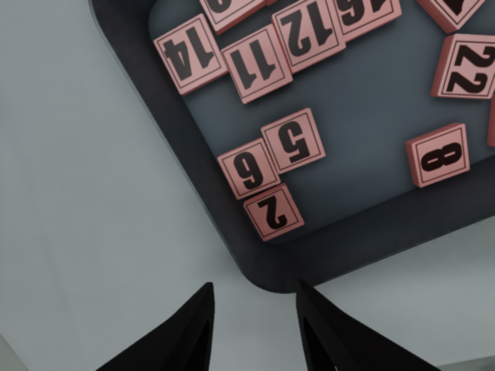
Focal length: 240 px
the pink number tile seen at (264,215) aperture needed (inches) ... 1.2
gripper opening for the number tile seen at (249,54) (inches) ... 1.2
